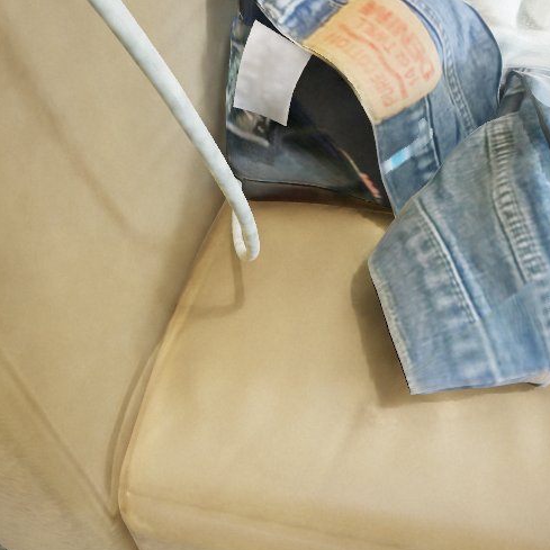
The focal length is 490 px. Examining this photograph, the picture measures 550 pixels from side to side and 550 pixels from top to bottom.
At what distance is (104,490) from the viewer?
260 millimetres

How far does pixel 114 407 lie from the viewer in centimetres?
25.6

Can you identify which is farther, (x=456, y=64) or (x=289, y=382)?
(x=456, y=64)

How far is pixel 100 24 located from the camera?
0.19 m

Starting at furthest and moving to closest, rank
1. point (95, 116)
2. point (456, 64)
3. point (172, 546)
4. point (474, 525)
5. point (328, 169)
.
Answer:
point (328, 169)
point (456, 64)
point (172, 546)
point (474, 525)
point (95, 116)

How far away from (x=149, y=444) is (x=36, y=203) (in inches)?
5.96

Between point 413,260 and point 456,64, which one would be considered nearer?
point 413,260

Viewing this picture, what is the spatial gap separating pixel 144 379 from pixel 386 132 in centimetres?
20.6

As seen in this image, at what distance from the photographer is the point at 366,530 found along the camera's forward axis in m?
0.24

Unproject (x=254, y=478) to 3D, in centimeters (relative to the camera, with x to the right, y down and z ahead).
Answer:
(-1.0, 10.4, 25.0)

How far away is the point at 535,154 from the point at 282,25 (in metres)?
0.16

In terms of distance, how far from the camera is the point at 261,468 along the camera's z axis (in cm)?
25.2

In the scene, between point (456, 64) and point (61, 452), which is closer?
point (61, 452)

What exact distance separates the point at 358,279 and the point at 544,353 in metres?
0.12

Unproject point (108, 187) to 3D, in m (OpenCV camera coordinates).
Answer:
(-0.071, -0.037, 0.212)

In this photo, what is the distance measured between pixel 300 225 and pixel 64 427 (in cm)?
21.2

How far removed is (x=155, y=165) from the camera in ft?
0.86

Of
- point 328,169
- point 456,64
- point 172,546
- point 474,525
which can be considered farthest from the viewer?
point 328,169

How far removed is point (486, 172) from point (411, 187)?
0.07 metres

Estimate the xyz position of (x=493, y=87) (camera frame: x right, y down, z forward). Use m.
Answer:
(0.147, -0.126, 0.332)

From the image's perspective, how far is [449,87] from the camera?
31.1 centimetres

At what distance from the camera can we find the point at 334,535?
0.25 meters

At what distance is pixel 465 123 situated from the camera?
32.3cm
